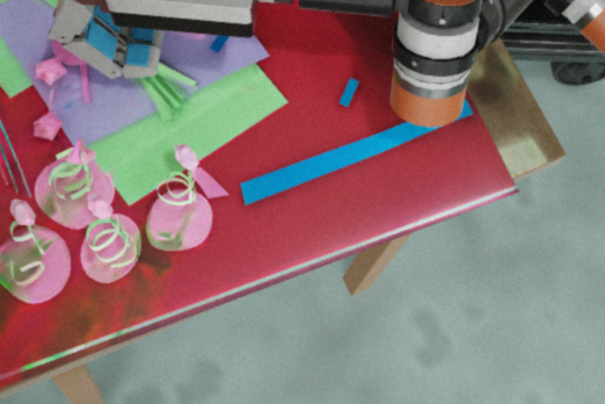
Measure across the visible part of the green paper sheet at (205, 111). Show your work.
True size ≈ 18.2 cm
Edge pixels: (109, 174), (264, 74)
Size in the image = √((264 - 109)² + (174 - 74)²) = 184 px
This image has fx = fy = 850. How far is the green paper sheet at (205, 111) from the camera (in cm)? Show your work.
Depth = focal length · true size / size in the image = 850 · 18.2 / 184 = 84.1 cm
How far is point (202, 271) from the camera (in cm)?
78.1
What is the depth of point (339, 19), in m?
0.916
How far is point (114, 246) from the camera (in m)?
0.765
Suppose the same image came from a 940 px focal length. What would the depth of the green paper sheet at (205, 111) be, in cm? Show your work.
Depth = focal length · true size / size in the image = 940 · 18.2 / 184 = 93.0 cm
